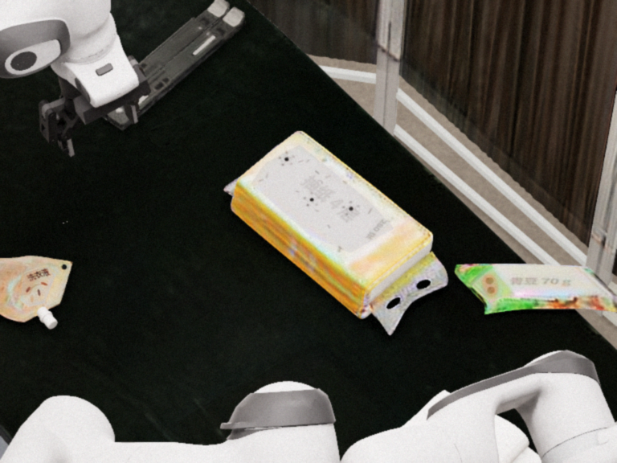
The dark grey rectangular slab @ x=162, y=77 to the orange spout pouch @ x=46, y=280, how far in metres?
around 0.40 m

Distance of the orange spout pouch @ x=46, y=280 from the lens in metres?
around 3.29 m

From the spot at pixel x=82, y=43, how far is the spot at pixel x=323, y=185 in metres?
around 0.56 m

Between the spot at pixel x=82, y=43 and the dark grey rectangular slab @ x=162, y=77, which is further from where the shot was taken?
the dark grey rectangular slab @ x=162, y=77

